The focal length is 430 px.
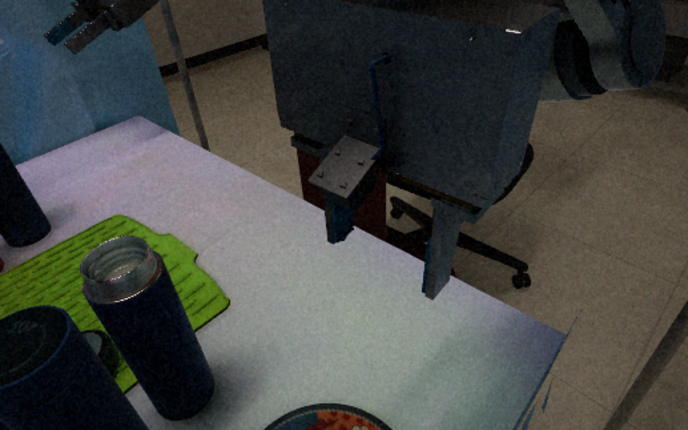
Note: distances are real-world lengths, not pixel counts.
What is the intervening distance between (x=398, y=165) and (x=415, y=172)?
0.011 metres

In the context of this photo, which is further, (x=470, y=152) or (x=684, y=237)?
(x=684, y=237)

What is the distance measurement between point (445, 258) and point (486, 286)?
134.4cm

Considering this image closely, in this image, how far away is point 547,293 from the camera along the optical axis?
58.37 inches

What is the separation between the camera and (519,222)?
176.4 centimetres

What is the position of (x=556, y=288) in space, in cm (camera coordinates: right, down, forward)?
(73.6, 25.1, 149.8)

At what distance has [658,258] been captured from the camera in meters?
1.573

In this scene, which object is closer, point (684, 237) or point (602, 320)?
point (602, 320)

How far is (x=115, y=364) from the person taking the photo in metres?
0.505

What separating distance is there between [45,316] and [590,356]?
1.412m

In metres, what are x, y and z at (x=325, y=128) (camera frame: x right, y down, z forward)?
(-0.011, -0.051, 0.252)

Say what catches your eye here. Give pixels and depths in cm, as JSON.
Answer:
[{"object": "dark blue cylinder", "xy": [21, 364], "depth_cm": 27.1}, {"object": "open dark blue thermos", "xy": [153, 337], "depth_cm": 37.8}]

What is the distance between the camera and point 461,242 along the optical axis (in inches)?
59.38

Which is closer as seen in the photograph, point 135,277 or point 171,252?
point 135,277

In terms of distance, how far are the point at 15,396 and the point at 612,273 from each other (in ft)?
5.621

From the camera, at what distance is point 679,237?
5.409ft

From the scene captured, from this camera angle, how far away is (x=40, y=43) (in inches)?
32.66

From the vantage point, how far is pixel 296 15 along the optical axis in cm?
22.2
